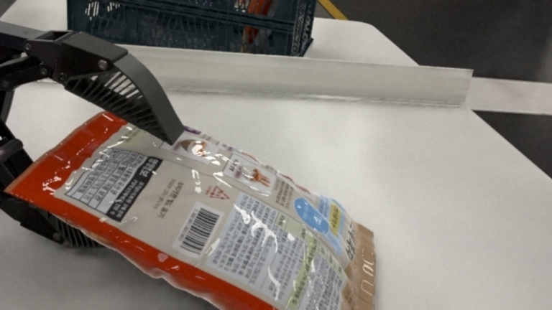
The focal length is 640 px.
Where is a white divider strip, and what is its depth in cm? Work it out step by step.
Location: (401, 89)
Edge pixels: (290, 96), (293, 56)
Size in pixels = sqrt((293 - 290)^2 + (96 - 56)^2) = 40 px
Physical size ≈ 4.7 cm
Distance from the camera = focal length * physical size / size in pixels = 640 * 4.7 / 40 = 75.2 cm
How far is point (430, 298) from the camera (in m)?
0.42
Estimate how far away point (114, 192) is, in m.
0.34
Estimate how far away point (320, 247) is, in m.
0.38
